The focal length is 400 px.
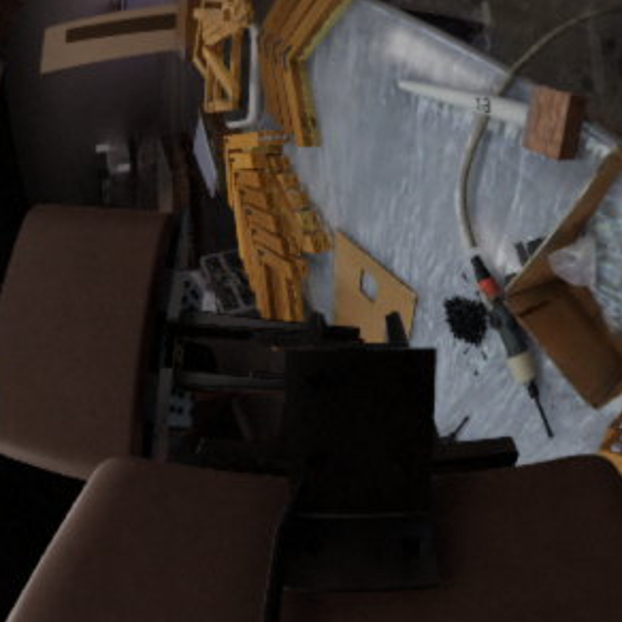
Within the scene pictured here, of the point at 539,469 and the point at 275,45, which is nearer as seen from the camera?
the point at 539,469

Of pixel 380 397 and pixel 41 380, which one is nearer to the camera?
pixel 380 397

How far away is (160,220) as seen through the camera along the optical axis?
0.194 meters

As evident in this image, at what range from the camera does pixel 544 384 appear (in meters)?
0.591

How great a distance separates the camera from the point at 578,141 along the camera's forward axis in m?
0.402

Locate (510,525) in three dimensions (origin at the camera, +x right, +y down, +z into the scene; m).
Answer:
(0.039, 0.047, 0.069)

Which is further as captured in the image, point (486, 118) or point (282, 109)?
point (282, 109)

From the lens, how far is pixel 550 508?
7.0 cm

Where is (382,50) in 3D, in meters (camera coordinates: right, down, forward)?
(0.140, -0.530, 0.685)

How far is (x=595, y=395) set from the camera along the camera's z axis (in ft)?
1.298

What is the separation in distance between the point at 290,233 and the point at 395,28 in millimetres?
709

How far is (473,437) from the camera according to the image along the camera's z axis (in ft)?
2.628

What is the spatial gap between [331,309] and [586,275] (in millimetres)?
918

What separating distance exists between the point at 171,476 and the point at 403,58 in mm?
788

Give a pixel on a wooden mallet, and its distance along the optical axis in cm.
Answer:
(552,122), 38.8 cm

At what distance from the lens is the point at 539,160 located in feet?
1.556

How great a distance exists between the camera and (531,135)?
0.425 meters
